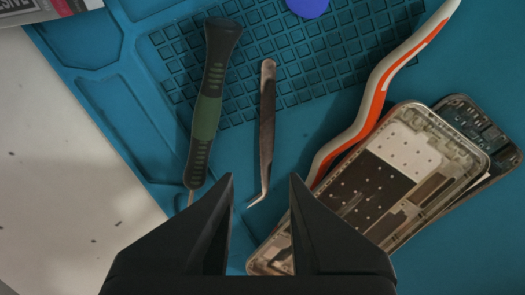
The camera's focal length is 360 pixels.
1. In end-effector terms, how much left/right and up/down until the tool tip points at the dark green screwdriver located at <217, 29>?
19 mm left, 65 mm up
2. Does the TCP fall short of the curved tweezers after 18 mm along its heading? (yes/no)
Yes
3. The dark green screwdriver located at <217, 29> — depth?
~156 mm
4. Which way and how far, on each of its three axes, should the hand travel to reach the spot at <382, 6>?
56 mm right, 71 mm up, 42 mm forward
5. in gripper frame, up/down to the spot at <286, 133>?
1 mm up
